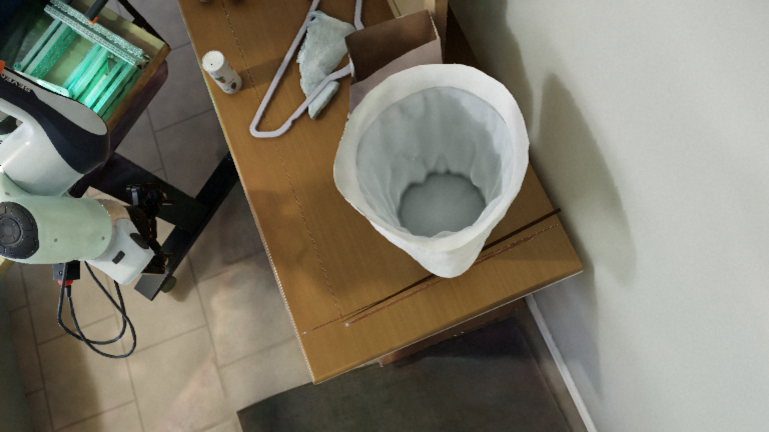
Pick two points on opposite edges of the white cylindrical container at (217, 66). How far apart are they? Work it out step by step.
Physical size ≈ 9.5 cm
Opposite edges: (206, 53), (238, 90)
Apparent size = √((238 − 206)² + (90 − 53)²) = 49 px
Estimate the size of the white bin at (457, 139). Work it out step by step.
Physical size ≈ 24.4 cm
Opposite edges: (382, 234), (486, 74)
Apparent size = √((486 − 382)² + (234 − 74)²) = 191 px
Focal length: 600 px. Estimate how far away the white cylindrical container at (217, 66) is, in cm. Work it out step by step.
Distance from the camera = focal length × physical size / apparent size = 600 × 9.5 / 49 = 116.3 cm
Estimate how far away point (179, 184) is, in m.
2.088
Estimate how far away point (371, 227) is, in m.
1.061
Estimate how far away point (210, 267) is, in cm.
200.1
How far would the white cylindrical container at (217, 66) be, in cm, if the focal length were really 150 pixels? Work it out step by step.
Distance from the camera = focal length × physical size / apparent size = 150 × 9.5 / 49 = 29.1 cm
